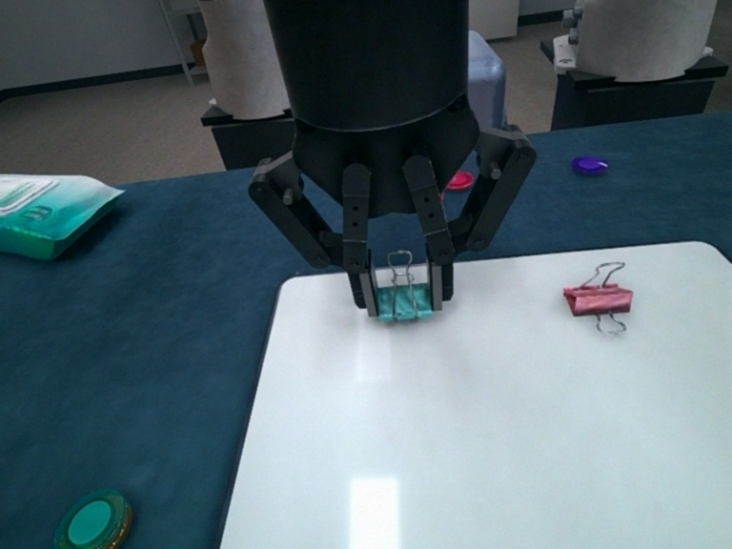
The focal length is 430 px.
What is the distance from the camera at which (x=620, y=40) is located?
510 millimetres

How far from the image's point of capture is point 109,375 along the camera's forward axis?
0.912ft

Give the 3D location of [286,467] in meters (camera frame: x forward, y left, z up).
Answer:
(0.210, 0.039, -0.094)

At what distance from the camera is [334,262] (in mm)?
236

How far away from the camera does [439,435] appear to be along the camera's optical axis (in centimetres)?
21.2

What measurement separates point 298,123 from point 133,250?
27.5 centimetres

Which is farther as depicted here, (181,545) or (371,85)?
(181,545)

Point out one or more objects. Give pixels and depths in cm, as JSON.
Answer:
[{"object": "teal binder clip", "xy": [400, 300], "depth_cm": 26.2}, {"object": "pink binder clip", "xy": [595, 303], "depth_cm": 25.2}, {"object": "teal disc", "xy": [105, 507], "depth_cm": 19.9}]

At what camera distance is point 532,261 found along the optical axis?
0.299m

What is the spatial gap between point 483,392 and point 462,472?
0.045 metres

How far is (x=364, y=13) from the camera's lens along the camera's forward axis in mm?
132

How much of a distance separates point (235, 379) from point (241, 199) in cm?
22.6

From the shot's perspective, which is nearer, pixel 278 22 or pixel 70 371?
pixel 278 22

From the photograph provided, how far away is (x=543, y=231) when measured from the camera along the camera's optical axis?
0.333 meters

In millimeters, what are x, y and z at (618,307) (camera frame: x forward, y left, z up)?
(253, -148, -19)

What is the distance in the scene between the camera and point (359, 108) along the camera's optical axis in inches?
5.96

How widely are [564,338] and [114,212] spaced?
0.438m

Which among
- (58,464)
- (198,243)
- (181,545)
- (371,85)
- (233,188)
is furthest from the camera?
(233,188)
